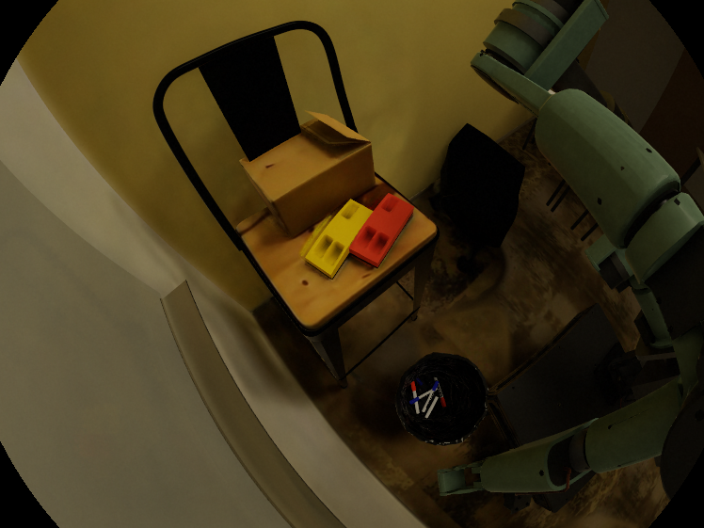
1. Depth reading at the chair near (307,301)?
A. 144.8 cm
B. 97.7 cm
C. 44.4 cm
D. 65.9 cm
C
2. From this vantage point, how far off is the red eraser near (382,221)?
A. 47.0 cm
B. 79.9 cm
A
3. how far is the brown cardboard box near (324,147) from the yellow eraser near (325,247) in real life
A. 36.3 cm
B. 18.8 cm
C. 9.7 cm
B
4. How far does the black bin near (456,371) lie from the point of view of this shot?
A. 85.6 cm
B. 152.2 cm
A
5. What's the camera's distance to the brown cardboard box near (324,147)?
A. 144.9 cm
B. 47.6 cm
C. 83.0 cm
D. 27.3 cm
B
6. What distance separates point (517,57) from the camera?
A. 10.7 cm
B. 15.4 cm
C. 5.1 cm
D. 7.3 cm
B
